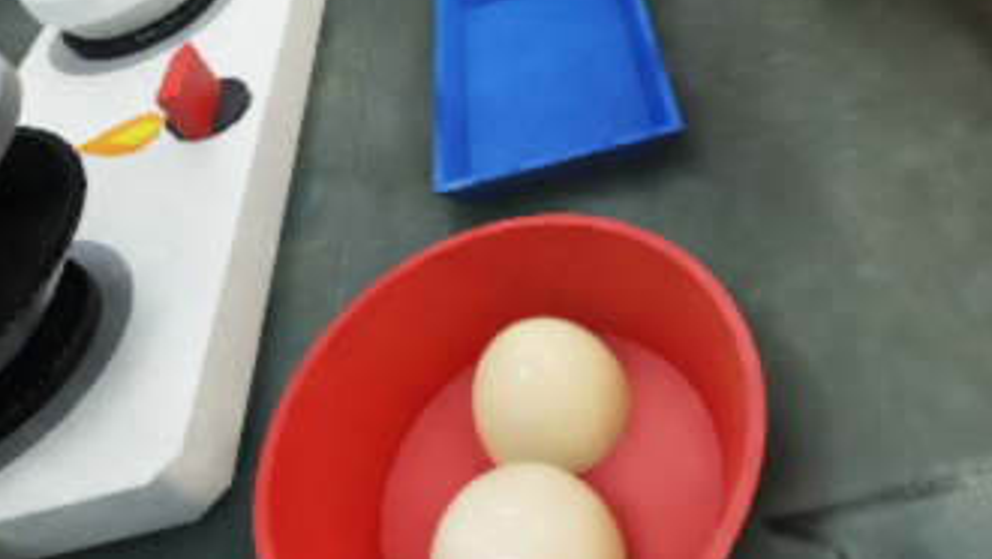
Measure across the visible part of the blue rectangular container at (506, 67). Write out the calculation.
Actual size ≈ 8.3 cm
Edges: (436, 99), (655, 39)
Size in pixels = sqrt((655 - 436)^2 + (99 - 39)^2) = 227 px
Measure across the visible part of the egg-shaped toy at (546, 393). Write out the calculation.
Actual size ≈ 4.0 cm
Edges: (472, 384), (630, 404)
Size in pixels = sqrt((630 - 472)^2 + (404 - 384)^2) = 159 px
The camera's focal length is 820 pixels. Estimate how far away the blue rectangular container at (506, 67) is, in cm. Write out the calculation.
Distance = focal length * actual size / size in pixels = 820 * 8.3 / 227 = 30.0 cm
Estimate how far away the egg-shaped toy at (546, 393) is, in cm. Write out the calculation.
Distance = focal length * actual size / size in pixels = 820 * 4.0 / 159 = 20.6 cm
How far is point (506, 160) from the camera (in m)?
0.285
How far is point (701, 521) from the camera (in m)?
0.187
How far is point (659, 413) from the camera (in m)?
0.207
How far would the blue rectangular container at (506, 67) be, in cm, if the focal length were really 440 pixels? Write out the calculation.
Distance = focal length * actual size / size in pixels = 440 * 8.3 / 227 = 16.1 cm
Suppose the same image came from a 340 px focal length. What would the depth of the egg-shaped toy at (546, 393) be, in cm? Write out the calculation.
Distance = focal length * actual size / size in pixels = 340 * 4.0 / 159 = 8.6 cm
